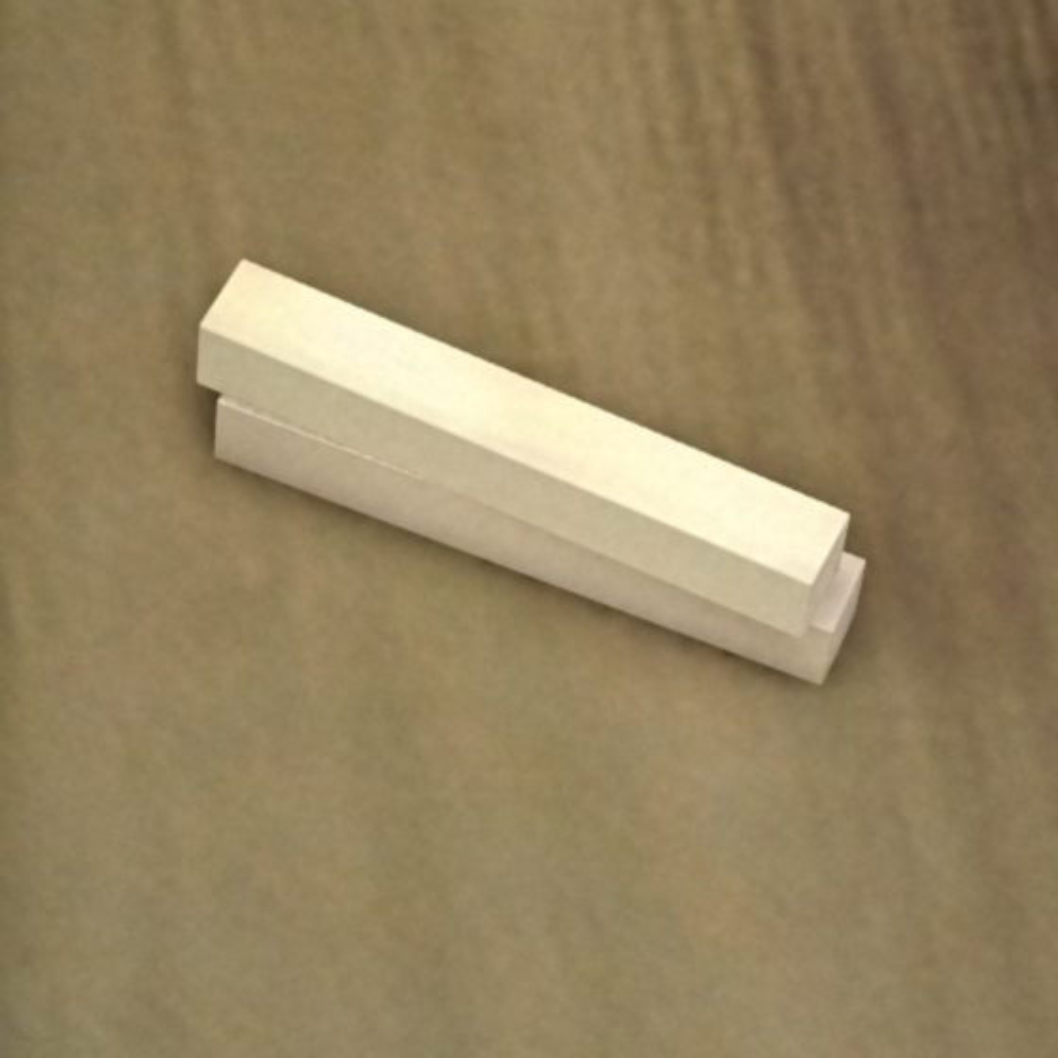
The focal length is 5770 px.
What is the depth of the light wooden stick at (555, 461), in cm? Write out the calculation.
Real span ≈ 7.1 cm
Endpoints: (206, 313), (832, 579)
Apparent span = sqrt((832 - 206)^2 + (579 - 313)^2) = 680 px
Depth = focal length * real span / apparent span = 5770 * 7.1 / 680 = 60.2 cm
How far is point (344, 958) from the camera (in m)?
0.57
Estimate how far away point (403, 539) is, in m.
0.60
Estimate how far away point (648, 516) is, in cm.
58.4
